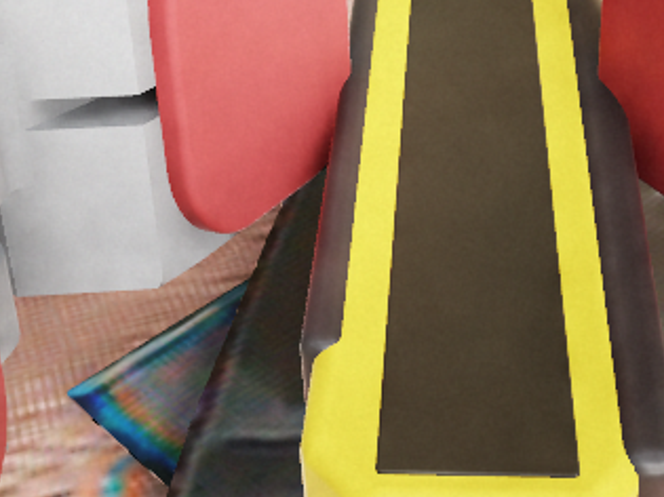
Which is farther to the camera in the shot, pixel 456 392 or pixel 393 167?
pixel 393 167

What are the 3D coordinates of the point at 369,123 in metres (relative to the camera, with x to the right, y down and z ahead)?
(0.004, -0.013, 0.125)

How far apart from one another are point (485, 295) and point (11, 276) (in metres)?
0.042

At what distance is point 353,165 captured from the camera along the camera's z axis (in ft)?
0.388

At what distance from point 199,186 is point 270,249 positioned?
6.6cm

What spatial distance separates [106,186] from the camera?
0.352ft

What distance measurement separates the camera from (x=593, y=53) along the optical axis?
13.3cm

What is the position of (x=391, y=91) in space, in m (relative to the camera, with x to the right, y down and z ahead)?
(0.006, -0.017, 0.129)

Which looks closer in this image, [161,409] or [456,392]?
[456,392]

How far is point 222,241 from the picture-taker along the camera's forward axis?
0.119 meters

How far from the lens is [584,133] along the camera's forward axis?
12.1 cm

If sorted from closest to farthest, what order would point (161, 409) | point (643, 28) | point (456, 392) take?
point (456, 392) → point (643, 28) → point (161, 409)

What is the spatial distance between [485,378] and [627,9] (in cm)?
4.6

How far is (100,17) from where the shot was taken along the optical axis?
0.101 m

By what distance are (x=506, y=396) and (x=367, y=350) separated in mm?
12

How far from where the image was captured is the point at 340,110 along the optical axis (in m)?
0.126

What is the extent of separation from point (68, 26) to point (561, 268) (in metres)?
0.046

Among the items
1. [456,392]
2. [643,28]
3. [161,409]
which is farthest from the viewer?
[161,409]

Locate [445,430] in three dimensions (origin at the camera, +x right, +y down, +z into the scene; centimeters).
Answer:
(0.9, 1.4, 9.1)

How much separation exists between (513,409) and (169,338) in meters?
0.081

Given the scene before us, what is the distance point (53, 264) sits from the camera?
111 millimetres

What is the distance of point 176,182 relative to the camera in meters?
0.109
